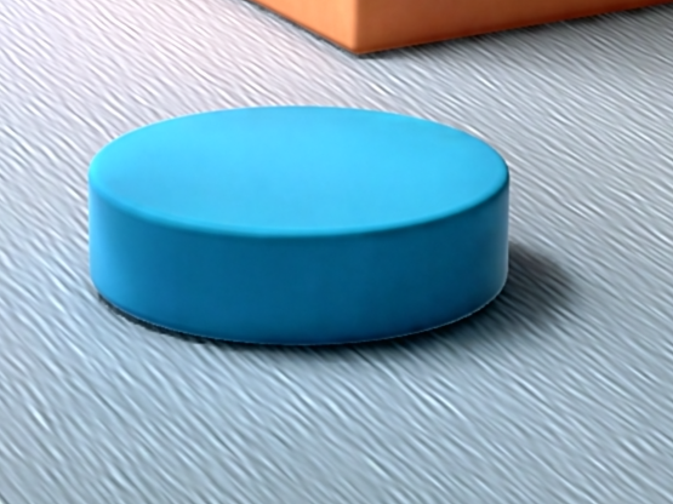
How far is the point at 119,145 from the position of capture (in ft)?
1.488

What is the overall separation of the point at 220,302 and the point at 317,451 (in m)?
0.034

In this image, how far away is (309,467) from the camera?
395 millimetres

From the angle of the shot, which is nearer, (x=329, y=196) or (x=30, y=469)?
(x=30, y=469)

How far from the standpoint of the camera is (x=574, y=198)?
48.2 cm

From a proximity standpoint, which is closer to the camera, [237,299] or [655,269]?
[237,299]

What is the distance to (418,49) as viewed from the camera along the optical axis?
548 mm

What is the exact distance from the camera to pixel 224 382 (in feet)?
1.374

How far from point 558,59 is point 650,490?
16.2 centimetres

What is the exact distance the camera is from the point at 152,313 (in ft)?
1.422

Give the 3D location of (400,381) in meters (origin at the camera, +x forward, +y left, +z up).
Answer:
(0.420, -0.007, -0.015)

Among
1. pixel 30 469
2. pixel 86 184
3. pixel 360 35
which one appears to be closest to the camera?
pixel 30 469

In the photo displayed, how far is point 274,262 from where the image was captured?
16.72 inches

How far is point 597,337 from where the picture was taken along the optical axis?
43.3 centimetres

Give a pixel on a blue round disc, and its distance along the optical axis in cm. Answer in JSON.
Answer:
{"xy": [433, 247], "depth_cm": 43.0}

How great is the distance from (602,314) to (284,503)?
6.9cm

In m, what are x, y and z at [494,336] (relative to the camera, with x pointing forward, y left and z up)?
(0.434, -0.018, -0.010)
